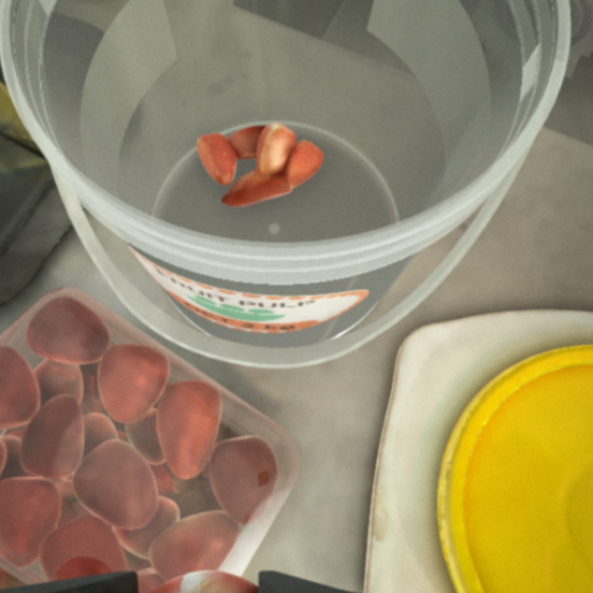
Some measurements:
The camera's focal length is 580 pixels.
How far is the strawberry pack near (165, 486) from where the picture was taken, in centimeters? 23.9 cm
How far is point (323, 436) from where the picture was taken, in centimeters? 29.9 cm
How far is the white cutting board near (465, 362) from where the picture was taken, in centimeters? 30.5 cm
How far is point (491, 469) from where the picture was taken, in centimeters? 28.4 cm
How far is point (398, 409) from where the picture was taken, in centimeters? 29.6 cm
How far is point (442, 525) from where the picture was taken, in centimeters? 27.8 cm
